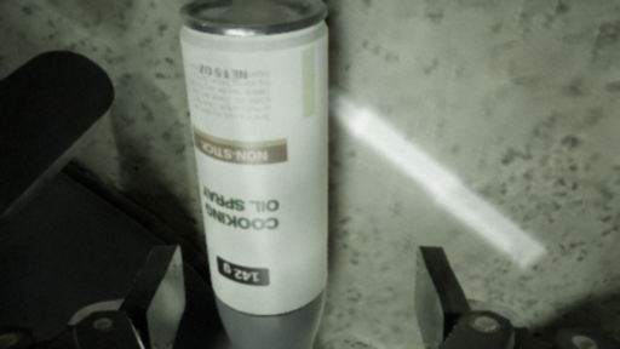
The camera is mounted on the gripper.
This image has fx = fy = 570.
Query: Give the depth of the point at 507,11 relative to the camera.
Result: approx. 20.8 centimetres
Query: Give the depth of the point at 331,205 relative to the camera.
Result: approx. 26.6 centimetres
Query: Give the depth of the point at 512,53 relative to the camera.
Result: approx. 21.5 centimetres
